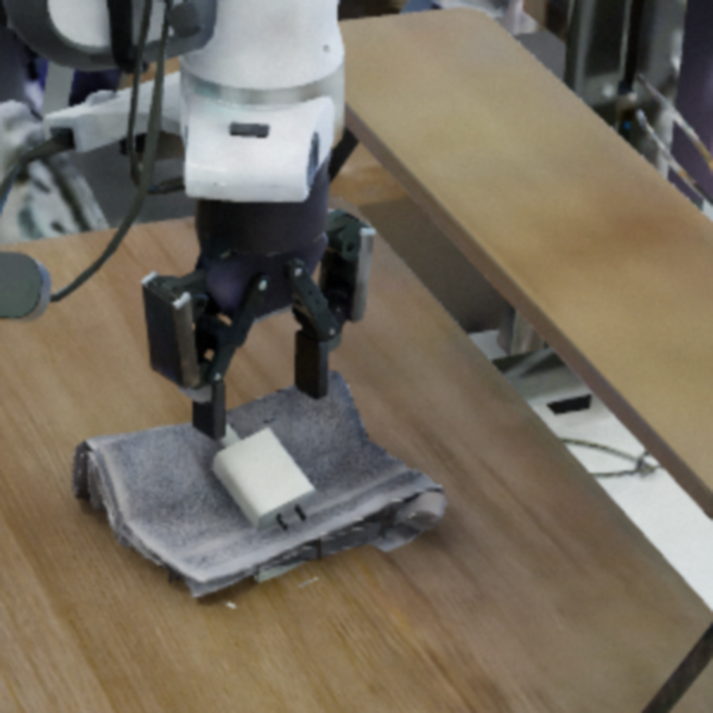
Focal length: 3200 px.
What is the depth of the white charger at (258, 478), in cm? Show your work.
Actual size ~ 4.0 cm
Opposite edges: (233, 497), (289, 455)
Size in pixels = sqrt((289 - 233)**2 + (497 - 455)**2) = 70 px
Distance from the camera = focal length * actual size / size in pixels = 3200 * 4.0 / 70 = 182.9 cm
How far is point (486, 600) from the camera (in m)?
1.776
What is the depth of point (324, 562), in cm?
180.4
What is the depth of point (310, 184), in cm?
166.0
